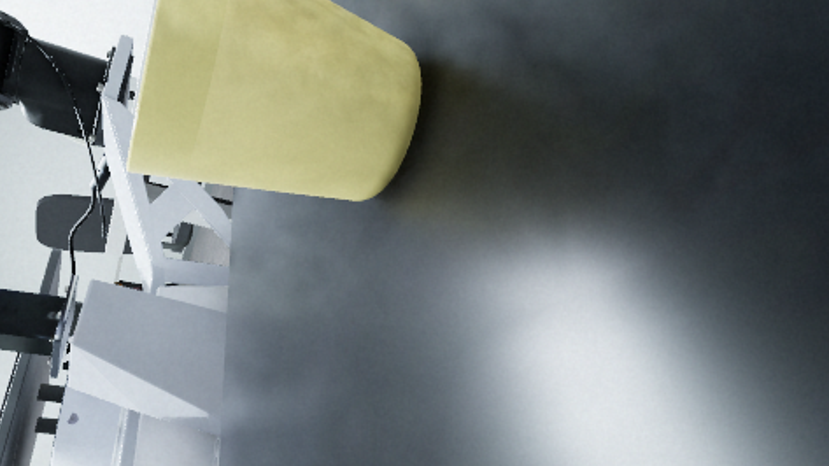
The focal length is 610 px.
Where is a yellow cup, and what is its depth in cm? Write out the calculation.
Position in the image: (233, 84)
Edges: (149, 44), (420, 98)
Size in pixels = √((420 - 149)² + (98 - 44)²) = 276 px
True size ≈ 8.1 cm
Depth = focal length · true size / size in pixels = 610 · 8.1 / 276 = 17.9 cm
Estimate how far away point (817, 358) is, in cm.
7.6
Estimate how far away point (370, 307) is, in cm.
20.9
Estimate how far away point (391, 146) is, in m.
0.194
